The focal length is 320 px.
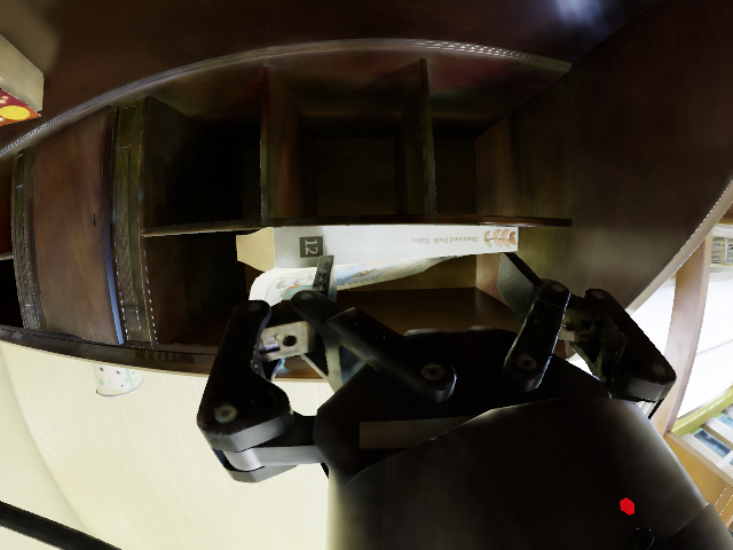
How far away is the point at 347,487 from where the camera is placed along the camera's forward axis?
0.155 ft

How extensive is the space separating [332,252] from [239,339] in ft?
0.263

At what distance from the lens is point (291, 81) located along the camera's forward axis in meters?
0.241

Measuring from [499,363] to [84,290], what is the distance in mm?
346

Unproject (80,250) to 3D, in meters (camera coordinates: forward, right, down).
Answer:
(0.225, -0.274, -0.024)

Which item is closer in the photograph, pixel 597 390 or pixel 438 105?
pixel 597 390

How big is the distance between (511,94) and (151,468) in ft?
3.381

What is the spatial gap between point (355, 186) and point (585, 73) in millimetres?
342

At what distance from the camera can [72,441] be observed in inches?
23.82

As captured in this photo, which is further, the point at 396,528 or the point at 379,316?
the point at 379,316

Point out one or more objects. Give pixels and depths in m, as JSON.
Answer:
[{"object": "dark brown cabinet", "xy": [72, 164], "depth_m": 0.213}]

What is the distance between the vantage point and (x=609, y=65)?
0.143m

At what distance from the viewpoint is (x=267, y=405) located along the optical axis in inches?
3.02

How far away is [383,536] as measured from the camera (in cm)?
3.3

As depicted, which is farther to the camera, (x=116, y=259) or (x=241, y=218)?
(x=241, y=218)

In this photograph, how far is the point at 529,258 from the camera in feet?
1.004

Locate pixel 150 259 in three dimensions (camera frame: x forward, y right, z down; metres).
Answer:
(0.238, -0.188, -0.013)

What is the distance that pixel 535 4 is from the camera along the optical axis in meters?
0.124
